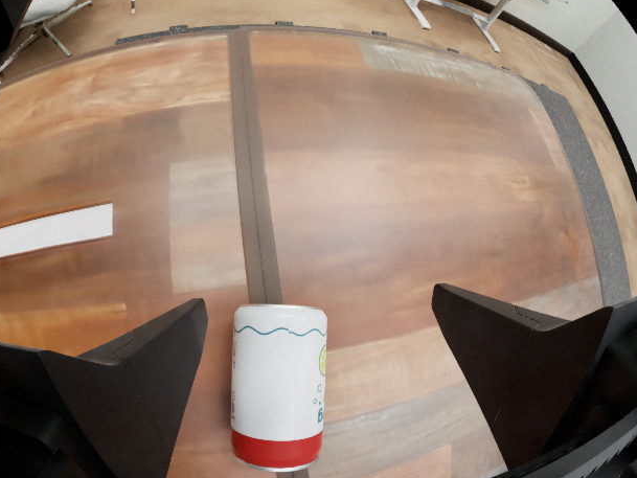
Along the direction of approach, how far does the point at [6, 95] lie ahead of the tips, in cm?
Around 15.3 centimeters
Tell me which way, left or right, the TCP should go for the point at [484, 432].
Right
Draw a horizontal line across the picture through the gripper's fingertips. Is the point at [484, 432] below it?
Yes
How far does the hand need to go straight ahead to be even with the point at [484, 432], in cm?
Around 3.8 centimeters
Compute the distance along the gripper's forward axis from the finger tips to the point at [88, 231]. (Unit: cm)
Around 8.9 centimeters
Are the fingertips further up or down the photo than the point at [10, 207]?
Down
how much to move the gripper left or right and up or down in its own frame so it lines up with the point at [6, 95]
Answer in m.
0.325 meters to the left / 0.153 meters up
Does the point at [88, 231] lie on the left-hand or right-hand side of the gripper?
Left
